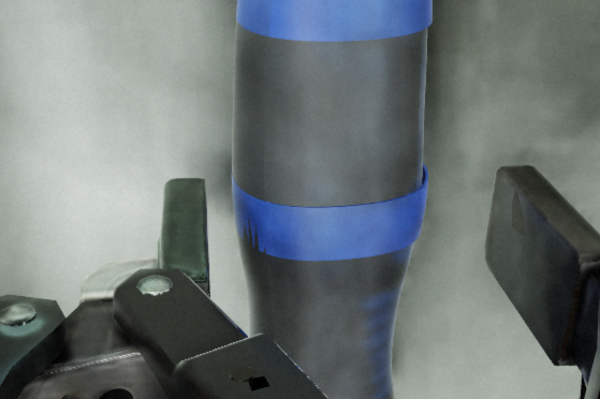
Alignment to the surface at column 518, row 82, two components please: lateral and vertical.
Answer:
38 millimetres right / 21 millimetres up.
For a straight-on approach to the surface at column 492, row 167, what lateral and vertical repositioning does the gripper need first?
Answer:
35 millimetres right / 2 millimetres up.
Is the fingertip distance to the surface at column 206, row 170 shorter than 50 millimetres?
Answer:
Yes.
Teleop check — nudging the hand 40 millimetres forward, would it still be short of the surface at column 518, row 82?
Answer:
No.
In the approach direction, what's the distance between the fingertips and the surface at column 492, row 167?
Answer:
Approximately 15 millimetres.
